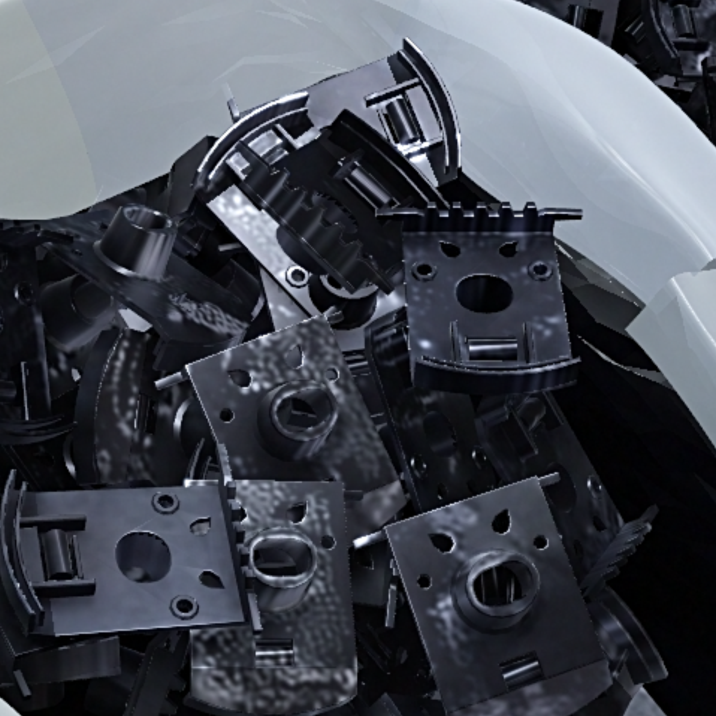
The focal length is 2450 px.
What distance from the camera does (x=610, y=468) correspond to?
63.0cm

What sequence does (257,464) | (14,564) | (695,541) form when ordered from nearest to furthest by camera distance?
1. (14,564)
2. (257,464)
3. (695,541)

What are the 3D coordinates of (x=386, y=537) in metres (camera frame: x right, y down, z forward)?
(0.006, 0.040, 0.549)

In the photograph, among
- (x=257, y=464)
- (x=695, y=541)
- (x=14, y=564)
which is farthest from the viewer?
(x=695, y=541)

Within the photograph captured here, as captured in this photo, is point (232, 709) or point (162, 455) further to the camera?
point (162, 455)

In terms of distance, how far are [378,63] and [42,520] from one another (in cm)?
16.9

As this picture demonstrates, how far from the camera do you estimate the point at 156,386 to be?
576mm

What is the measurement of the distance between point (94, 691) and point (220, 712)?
1.49 inches

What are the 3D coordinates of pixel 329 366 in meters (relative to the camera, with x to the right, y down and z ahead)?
(-0.007, 0.002, 0.582)

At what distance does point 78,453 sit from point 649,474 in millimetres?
148

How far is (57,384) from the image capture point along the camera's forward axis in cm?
60.5

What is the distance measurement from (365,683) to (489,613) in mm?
59

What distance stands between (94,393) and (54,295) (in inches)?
1.63

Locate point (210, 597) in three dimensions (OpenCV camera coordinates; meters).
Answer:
(-0.032, 0.052, 0.535)

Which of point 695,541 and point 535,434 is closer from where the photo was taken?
point 535,434

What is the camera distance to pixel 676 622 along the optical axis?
0.63m

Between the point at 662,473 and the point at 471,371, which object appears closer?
the point at 471,371

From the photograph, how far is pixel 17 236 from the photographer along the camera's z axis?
579 millimetres

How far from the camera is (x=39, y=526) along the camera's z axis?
1.757ft

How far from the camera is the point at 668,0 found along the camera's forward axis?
2.539 ft

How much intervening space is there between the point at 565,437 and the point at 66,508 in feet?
0.42

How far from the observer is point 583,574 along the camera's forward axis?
57.9 centimetres

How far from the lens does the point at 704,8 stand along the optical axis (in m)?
0.78
